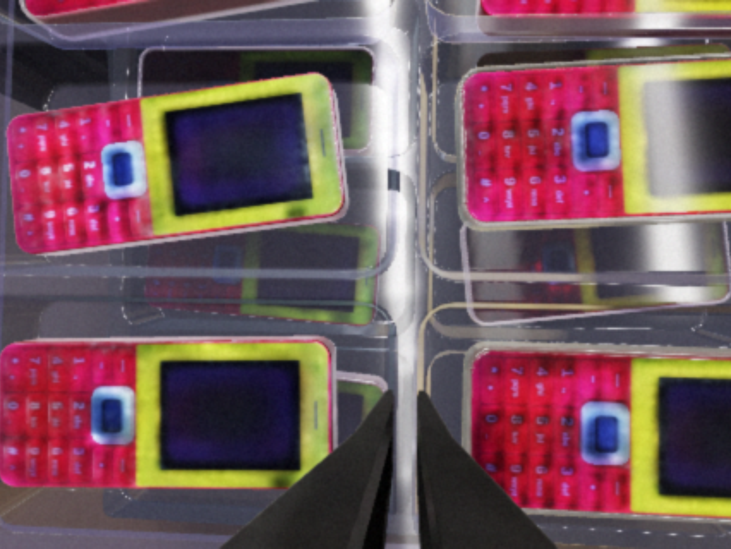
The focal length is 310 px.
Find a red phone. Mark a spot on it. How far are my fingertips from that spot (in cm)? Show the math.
Where the fingertips would meet: pixel (406, 404), depth: about 11.0 cm
Red phone: pixel (64, 424), depth: about 10.9 cm
Forward = object depth - fingertip depth = 10.9 - 11.0 = -0.1 cm
Right of the fingertips: about -12.1 cm
Down from the fingertips: about 0.7 cm
Straight-line distance = sqrt(forward^2 + right^2 + down^2) = sqrt((-0.1)^2 + (-12.1)^2 + 0.7^2) = 12.1 cm
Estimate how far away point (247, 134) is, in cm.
10.9
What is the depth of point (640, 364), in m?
0.101
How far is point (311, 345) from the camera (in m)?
0.106
